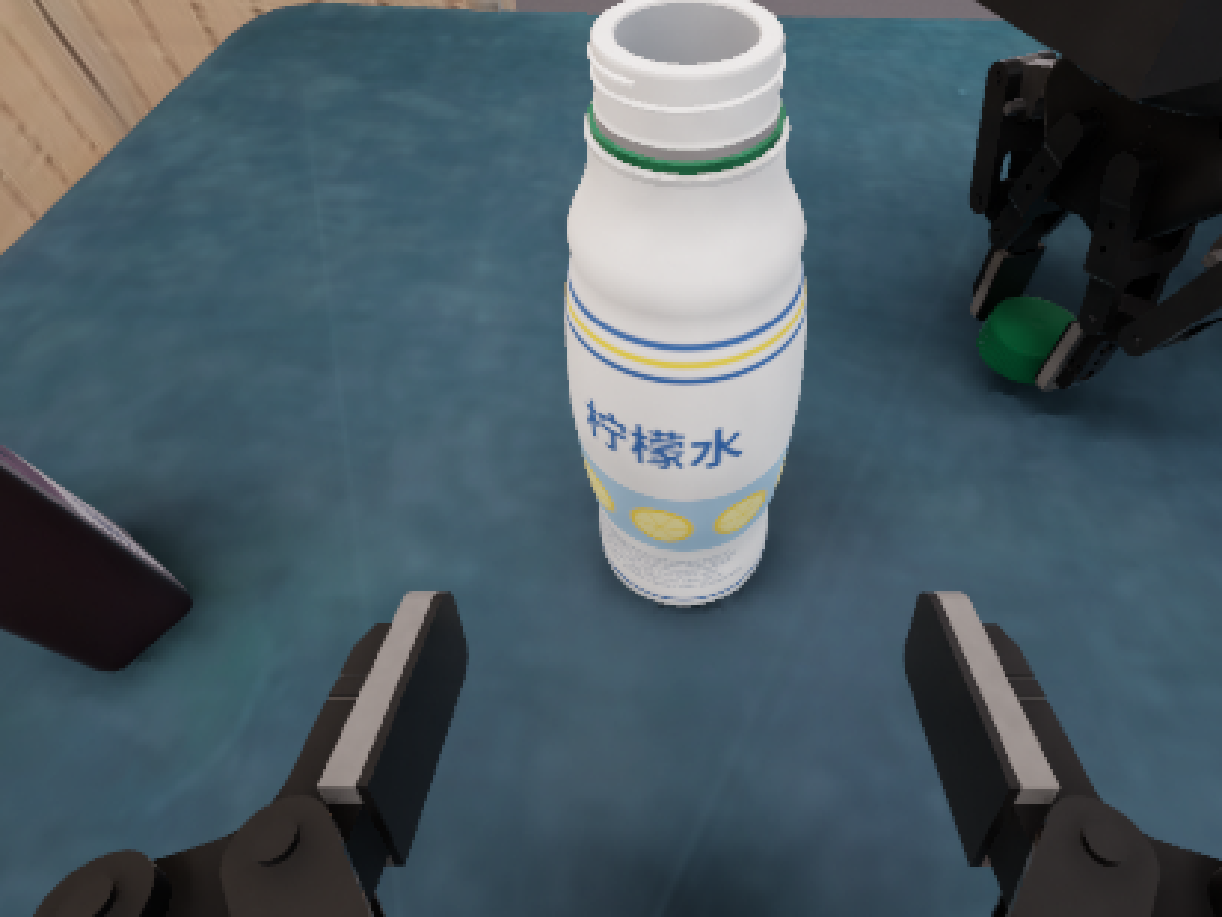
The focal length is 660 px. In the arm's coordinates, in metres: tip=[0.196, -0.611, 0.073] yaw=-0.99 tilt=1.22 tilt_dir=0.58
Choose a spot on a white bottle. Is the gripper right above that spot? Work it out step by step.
White bottle: pixel (674, 135)
Spot straight below the gripper: (683, 736)
Gap right in the picture ≈ -0.002 m
Gap up in the picture ≈ 0.059 m
Picture right, in the arm's axes = (cos(yaw), sin(yaw)) = (cos(-0.99), sin(-0.99)) = (0.549, -0.836)
Picture up, in the arm's axes = (-sin(yaw), cos(yaw)) = (0.836, 0.549)
Move = gap right × picture right + gap up × picture up = -0.002 × (0.549, -0.836) + 0.059 × (0.836, 0.549) = (0.048, 0.034) m
Goal = tip + move = (0.196, -0.611) + (0.048, 0.034) = (0.244, -0.577) m
Distance to move = √(0.048² + 0.034²) = 0.059 m
Lined up (within 0.02 m)? 0.059 ≥ 0.02, so no
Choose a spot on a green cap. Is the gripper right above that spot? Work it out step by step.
Green cap: pixel (1018, 321)
Spot straight below the gripper: (683, 736)
Gap right in the picture ≈ 0.151 m
Gap up in the picture ≈ 0.169 m
Picture right, in the arm's axes = (cos(yaw), sin(yaw)) = (cos(-0.99), sin(-0.99)) = (0.549, -0.836)
Picture up, in the arm's axes = (-sin(yaw), cos(yaw)) = (0.836, 0.549)
Move = gap right × picture right + gap up × picture up = 0.151 × (0.549, -0.836) + 0.169 × (0.836, 0.549) = (0.224, -0.033) m
Goal = tip + move = (0.196, -0.611) + (0.224, -0.033) = (0.420, -0.644) m
Distance to move = √(0.224² + (-0.033)²) = 0.226 m
Lined up (within 0.02 m)? 0.226 ≥ 0.02, so no
